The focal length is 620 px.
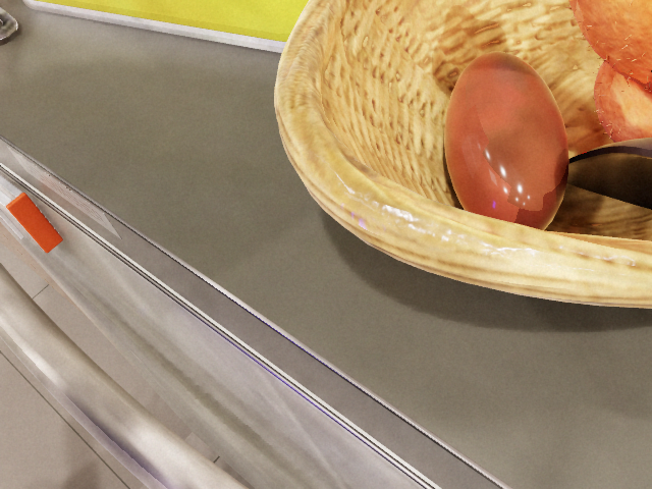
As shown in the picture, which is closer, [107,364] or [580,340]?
[580,340]

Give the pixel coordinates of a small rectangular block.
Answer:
(11, 209)

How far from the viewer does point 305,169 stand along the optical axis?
0.12 m

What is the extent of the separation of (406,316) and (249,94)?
0.421 feet

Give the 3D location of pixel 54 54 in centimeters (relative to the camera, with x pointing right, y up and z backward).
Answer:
(-13.5, 9.5, -31.0)

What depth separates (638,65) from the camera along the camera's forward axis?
14.5cm

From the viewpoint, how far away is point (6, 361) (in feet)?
4.20

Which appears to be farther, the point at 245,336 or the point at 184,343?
the point at 184,343

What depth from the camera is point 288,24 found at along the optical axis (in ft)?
0.83

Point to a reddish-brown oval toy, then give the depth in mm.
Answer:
(507,132), 167 mm

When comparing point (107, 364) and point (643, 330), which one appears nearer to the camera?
point (643, 330)

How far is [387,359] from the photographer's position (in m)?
0.17

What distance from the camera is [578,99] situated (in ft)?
0.72

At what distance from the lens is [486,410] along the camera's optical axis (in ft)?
0.52

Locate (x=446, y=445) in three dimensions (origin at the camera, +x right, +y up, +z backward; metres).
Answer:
(0.030, -0.050, -0.156)

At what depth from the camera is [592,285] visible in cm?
9.9

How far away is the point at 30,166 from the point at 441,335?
19.9cm

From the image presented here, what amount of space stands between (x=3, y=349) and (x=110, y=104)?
120.9 centimetres
